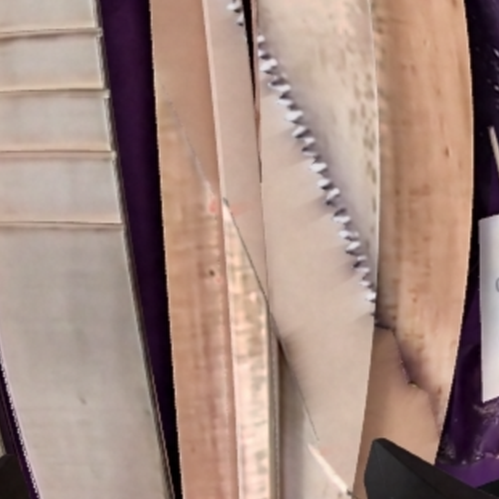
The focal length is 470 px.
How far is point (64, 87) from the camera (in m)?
0.187
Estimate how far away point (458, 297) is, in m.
0.215
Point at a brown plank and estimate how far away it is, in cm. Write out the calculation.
Location: (215, 276)
Edges: (163, 229), (262, 222)
Size in the image = sqrt((262 - 163)**2 + (229 - 222)**2) = 99 px
True size ~ 4.3 cm
Depth = focal length * true size / size in the image = 470 * 4.3 / 99 = 20.4 cm
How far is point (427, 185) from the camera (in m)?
0.202
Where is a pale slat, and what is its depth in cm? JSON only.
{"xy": [20, 198], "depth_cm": 19.7}
